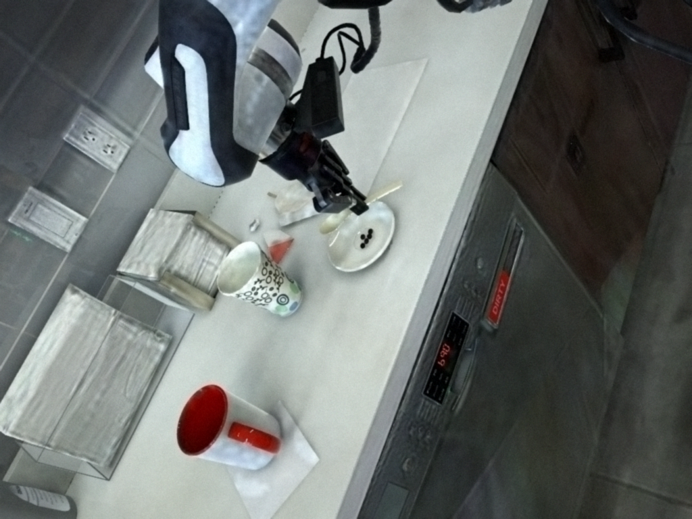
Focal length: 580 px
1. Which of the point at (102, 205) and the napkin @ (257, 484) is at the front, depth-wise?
The napkin @ (257, 484)
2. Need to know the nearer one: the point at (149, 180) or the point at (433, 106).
The point at (433, 106)
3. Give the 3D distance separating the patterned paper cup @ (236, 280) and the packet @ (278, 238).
5.7 inches
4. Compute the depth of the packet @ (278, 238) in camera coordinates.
39.5 inches
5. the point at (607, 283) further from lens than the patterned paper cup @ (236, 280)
Yes
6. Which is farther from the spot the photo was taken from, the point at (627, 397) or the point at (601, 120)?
The point at (627, 397)
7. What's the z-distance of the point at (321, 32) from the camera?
51.0 inches
